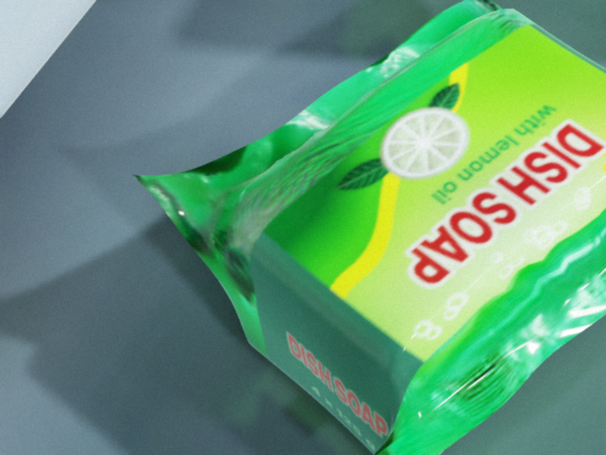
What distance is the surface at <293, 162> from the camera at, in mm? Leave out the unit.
486

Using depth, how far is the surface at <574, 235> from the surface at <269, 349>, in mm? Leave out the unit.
88

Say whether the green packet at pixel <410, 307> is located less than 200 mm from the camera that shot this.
Nope

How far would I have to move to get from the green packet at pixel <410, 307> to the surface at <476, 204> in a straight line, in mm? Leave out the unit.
36

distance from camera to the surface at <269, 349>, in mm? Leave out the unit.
502

